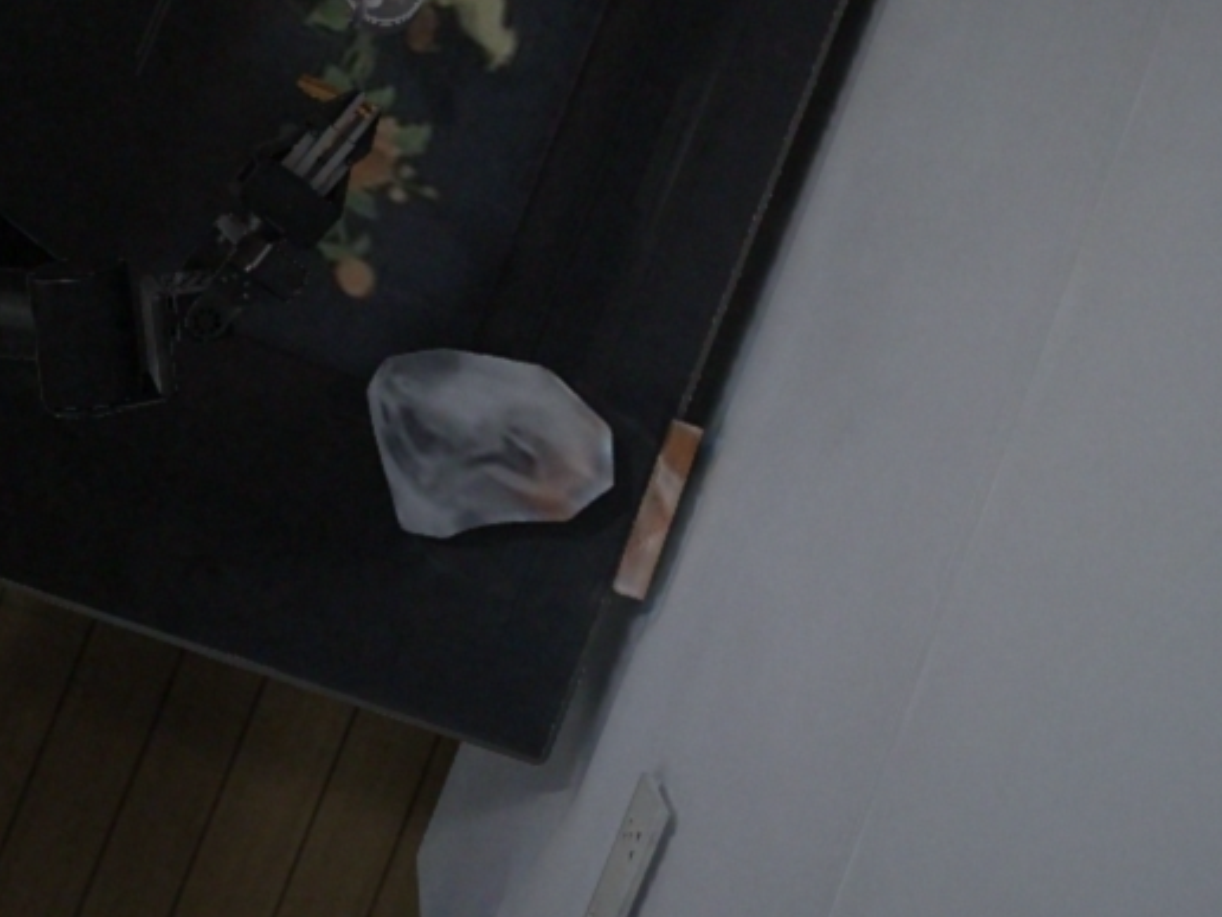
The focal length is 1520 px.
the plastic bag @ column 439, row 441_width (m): 0.24
